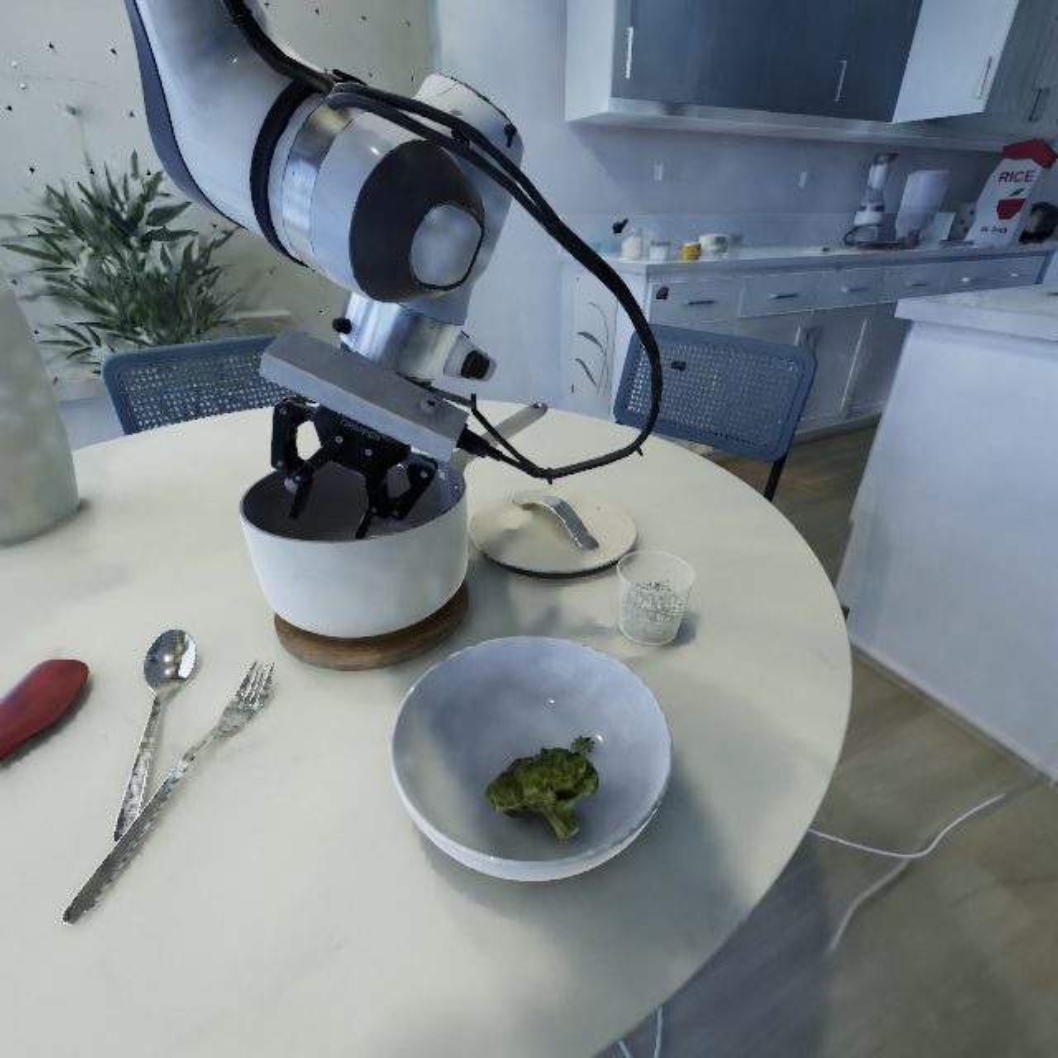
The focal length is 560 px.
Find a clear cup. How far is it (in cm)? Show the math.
Location: (648, 627)
Edges: (656, 550), (656, 644)
Span in the image = 644 - 550 = 94 px
True span ≈ 8.8 cm
Distance = focal length × true span / span in the image = 560 × 8.8 / 94 = 52.4 cm
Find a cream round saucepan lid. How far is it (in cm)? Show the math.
Location: (544, 533)
Edges: (469, 533), (637, 533)
Span in the image = 637 - 469 = 168 px
True span ≈ 19.8 cm
Distance = focal length × true span / span in the image = 560 × 19.8 / 168 = 66.0 cm
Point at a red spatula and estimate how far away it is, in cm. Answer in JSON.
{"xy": [28, 698], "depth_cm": 43.1}
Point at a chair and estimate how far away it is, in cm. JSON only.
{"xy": [706, 341], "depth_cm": 136.4}
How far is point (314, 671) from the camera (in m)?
0.48
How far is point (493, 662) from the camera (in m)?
0.43
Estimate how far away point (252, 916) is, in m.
0.31
